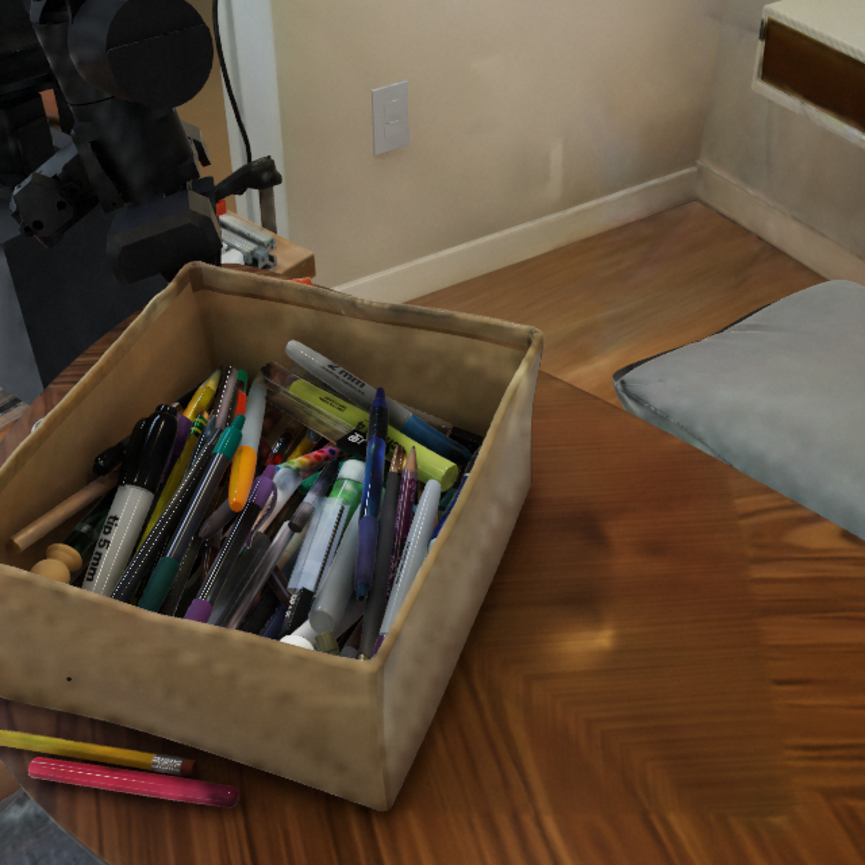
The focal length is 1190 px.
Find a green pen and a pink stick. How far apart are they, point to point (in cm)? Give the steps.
Green pen: at (231, 437), depth: about 60.8 cm
Pink stick: at (79, 769), depth: about 52.5 cm
Offset in the image plane: about 15.6 cm
Depth offset = 60.8 - 52.5 = 8.3 cm
Distance = sqrt(offset in the image plane^2 + depth offset^2) = sqrt(15.6^2 + 8.3^2) = 17.7 cm
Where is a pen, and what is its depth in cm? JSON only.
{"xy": [199, 607], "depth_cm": 55.4}
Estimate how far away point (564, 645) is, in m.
0.587
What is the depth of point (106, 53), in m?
0.590
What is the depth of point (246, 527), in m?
0.587
